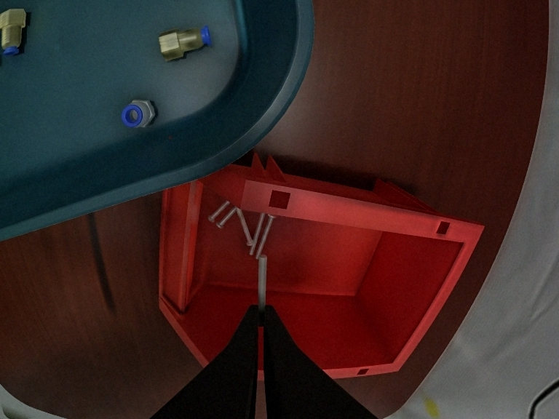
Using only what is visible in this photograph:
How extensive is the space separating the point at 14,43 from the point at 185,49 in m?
0.108

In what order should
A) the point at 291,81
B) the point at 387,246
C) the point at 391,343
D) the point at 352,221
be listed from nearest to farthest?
the point at 291,81 < the point at 352,221 < the point at 391,343 < the point at 387,246

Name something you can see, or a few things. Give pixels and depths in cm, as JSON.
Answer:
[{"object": "beige connector", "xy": [13, 41], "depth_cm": 9.0}, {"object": "grey push fitting", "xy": [137, 110], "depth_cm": 11.3}]

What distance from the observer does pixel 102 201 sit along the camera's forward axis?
0.086 meters

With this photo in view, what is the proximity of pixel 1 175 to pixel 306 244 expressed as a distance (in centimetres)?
21.6

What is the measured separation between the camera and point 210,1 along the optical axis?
0.383 ft

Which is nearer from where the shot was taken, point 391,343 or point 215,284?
point 391,343

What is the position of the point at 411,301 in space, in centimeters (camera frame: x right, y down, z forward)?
(7.7, 5.4, 15.0)

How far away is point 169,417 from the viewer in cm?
3.9

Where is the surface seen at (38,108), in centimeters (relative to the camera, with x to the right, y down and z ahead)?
(-14.1, -5.9, 11.9)

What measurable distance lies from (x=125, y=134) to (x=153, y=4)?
7.2 cm

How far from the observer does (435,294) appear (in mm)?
133

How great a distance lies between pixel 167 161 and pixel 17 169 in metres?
0.133

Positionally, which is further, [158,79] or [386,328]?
[386,328]

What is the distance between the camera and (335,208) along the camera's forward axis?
101mm

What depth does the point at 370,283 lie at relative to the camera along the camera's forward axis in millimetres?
192

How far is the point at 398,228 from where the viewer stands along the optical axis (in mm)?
110

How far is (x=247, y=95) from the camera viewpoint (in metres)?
0.114
